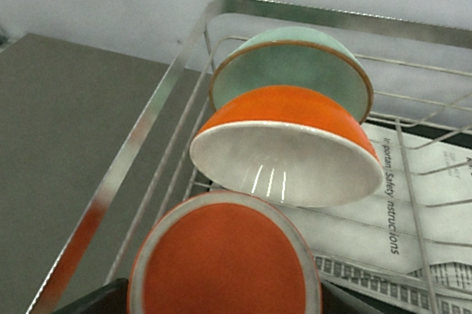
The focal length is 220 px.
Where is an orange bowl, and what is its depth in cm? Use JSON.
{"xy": [322, 142], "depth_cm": 16.8}
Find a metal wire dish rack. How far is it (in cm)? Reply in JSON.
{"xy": [80, 237], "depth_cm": 9.2}
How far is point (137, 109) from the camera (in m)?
0.278
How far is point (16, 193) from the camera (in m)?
0.218
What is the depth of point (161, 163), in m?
0.143
